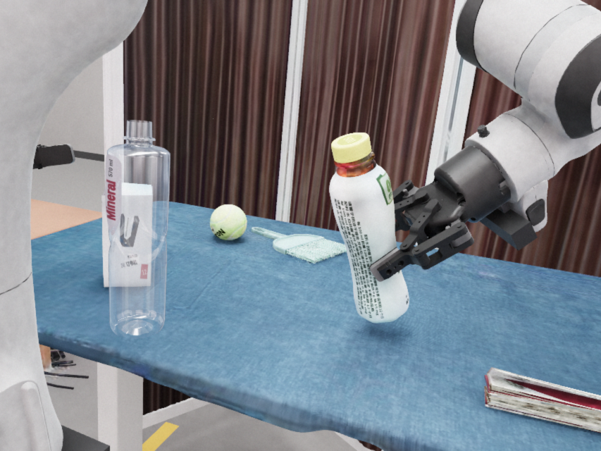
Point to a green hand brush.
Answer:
[319,251]

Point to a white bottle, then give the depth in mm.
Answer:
[376, 303], 566 mm

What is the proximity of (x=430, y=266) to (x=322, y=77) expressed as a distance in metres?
0.885

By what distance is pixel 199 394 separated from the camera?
1.617 ft

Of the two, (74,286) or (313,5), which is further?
(313,5)

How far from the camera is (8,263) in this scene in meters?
0.298

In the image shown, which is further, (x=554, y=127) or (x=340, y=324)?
(x=340, y=324)

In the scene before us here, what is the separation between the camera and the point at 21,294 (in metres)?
0.314

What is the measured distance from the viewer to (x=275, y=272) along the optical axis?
0.779 m

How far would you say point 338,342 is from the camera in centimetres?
57.9

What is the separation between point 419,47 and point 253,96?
0.454 m

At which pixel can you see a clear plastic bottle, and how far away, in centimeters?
(139, 285), 52.2 centimeters

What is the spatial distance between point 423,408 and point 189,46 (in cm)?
97.9

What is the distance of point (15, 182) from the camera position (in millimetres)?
291

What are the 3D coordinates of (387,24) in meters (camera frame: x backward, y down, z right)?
(-1.120, -0.448, 0.193)

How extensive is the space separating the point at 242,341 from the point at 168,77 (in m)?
0.788

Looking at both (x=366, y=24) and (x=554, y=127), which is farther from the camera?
(x=366, y=24)

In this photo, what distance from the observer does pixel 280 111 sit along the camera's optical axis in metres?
1.380

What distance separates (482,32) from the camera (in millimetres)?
506

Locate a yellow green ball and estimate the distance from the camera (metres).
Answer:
(233, 217), 0.885 metres

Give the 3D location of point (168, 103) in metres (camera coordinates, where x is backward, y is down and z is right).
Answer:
(-1.161, -0.282, -0.308)
